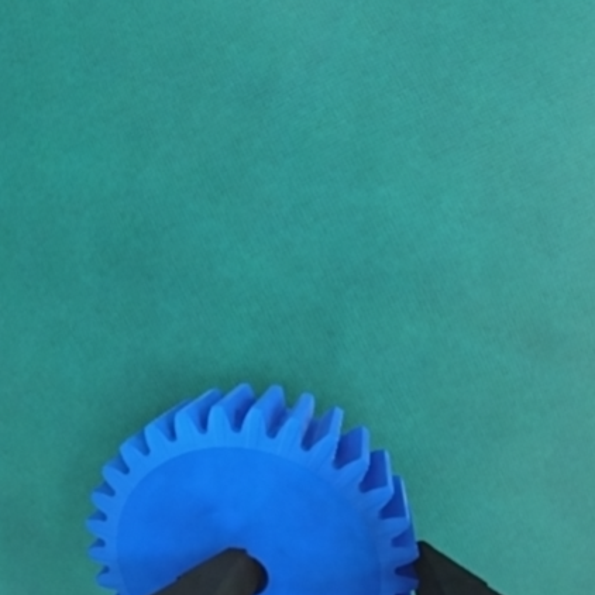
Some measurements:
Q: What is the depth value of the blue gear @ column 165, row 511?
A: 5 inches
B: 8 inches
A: A: 5 inches
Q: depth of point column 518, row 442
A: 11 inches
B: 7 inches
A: B: 7 inches
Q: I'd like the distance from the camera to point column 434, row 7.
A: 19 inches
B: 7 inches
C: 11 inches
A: B: 7 inches
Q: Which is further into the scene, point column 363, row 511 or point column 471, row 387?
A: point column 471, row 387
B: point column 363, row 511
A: A: point column 471, row 387
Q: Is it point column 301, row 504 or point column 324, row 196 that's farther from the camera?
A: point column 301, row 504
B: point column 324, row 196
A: B: point column 324, row 196
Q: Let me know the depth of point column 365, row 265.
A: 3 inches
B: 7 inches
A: B: 7 inches
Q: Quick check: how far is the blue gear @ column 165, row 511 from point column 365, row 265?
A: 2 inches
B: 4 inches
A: B: 4 inches
